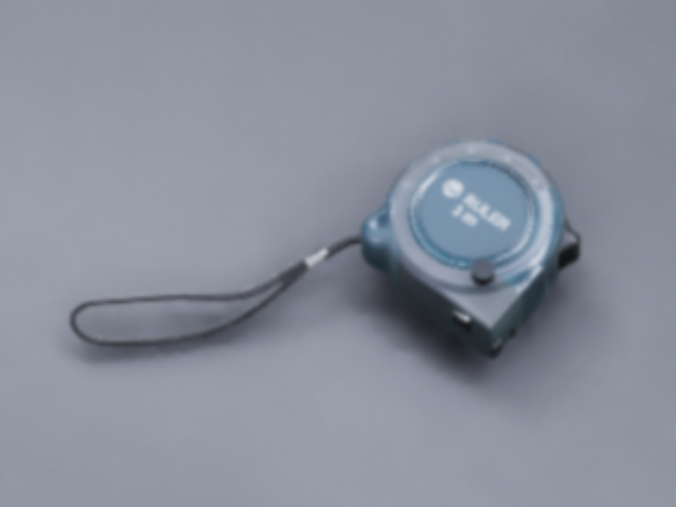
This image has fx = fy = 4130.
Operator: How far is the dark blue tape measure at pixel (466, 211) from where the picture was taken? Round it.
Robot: 135 cm
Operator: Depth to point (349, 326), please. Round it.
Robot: 137 cm
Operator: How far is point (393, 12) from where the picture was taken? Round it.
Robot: 144 cm
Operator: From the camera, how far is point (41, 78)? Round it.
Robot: 142 cm
